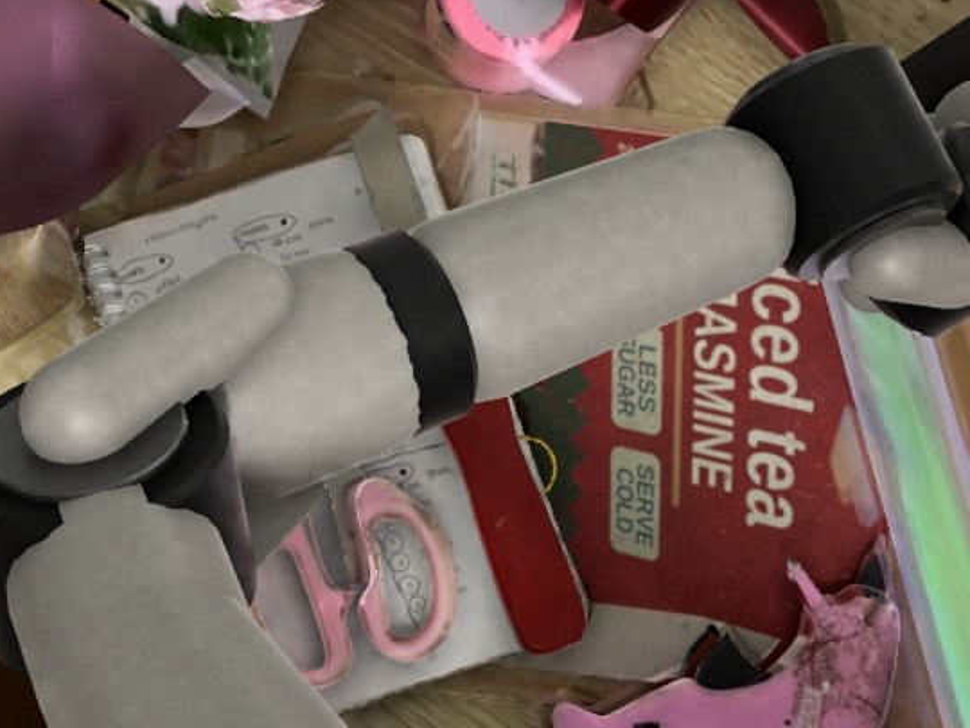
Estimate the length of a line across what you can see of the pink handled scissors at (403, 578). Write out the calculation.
Actual size ≈ 6.9 cm
Edge pixels: (378, 478), (423, 657)
Size in the image = √((423 - 378)² + (657 - 478)²) = 185 px
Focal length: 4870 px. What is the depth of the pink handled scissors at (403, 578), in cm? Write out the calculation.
Distance = focal length × actual size / size in the image = 4870 × 6.9 / 185 = 181.6 cm
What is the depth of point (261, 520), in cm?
152.7
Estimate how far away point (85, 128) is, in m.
1.711
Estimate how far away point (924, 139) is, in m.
1.573
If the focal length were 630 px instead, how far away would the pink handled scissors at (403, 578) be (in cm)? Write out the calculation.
Distance = focal length × actual size / size in the image = 630 × 6.9 / 185 = 23.5 cm
